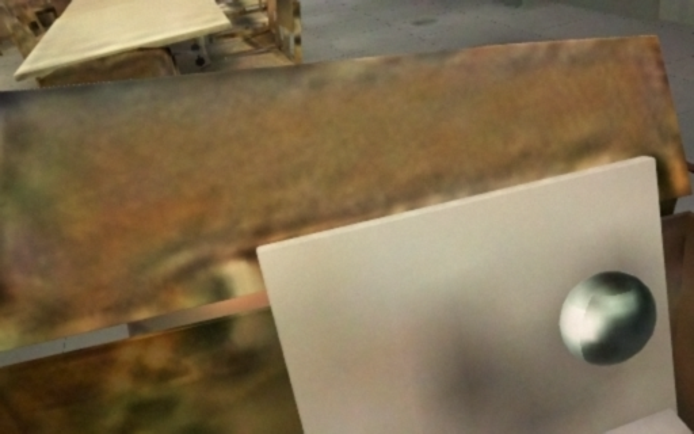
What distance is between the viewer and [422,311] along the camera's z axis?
29.5 cm

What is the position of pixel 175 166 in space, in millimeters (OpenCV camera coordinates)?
(-73, -22, 269)

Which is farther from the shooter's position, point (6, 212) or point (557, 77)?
point (557, 77)

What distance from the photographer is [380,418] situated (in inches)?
11.86

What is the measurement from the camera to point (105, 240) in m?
0.269

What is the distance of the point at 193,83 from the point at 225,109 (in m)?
0.017

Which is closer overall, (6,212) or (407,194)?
(6,212)

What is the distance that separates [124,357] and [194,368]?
32mm

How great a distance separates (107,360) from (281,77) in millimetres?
146

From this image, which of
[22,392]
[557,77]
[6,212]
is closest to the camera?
[6,212]

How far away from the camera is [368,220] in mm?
292

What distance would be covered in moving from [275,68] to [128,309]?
123 millimetres

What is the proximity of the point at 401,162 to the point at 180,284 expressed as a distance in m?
0.113

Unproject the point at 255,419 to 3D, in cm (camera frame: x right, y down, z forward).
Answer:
(-4.5, 10.0, 31.4)

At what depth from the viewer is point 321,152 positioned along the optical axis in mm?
282

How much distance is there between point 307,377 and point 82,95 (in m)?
0.154

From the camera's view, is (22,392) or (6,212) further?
(22,392)

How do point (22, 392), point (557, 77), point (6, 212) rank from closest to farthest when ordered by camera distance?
1. point (6, 212)
2. point (22, 392)
3. point (557, 77)

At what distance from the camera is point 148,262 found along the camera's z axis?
0.275 meters

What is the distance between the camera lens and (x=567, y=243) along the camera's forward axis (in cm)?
30.5

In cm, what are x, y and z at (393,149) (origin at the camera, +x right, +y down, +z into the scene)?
(2.1, -3.1, 28.9)

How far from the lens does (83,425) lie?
0.293 m

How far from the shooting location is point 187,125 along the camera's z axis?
267mm
